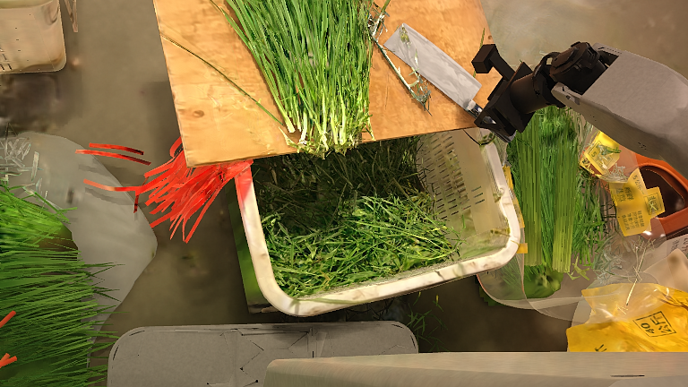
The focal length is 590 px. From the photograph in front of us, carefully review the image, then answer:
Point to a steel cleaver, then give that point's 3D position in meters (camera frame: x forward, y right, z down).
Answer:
(433, 67), at (1.049, 0.158, -0.224)

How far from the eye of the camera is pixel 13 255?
1062mm

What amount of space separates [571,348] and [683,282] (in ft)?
0.940

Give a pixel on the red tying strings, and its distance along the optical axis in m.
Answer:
(195, 187), 0.939 m

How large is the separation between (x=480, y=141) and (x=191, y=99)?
51.5cm

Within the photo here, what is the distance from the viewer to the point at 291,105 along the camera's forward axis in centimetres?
91.2

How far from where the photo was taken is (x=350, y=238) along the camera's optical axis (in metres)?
1.167

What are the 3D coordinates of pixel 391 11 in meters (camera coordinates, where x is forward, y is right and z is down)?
(1.058, 0.086, -0.327)

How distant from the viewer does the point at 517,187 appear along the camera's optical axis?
1.238 meters

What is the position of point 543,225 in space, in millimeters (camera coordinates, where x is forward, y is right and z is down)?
(1248, 422, 67)

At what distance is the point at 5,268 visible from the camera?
41.24 inches

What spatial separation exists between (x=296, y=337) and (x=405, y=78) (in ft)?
1.569

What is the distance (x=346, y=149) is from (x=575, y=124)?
1.857 feet

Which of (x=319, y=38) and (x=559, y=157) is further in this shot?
(x=559, y=157)

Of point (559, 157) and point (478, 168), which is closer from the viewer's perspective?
point (478, 168)

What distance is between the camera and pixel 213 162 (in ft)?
2.908

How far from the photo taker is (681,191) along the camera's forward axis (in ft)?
4.460

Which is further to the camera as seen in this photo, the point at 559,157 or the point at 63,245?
the point at 559,157

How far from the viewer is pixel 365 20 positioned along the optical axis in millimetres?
1000
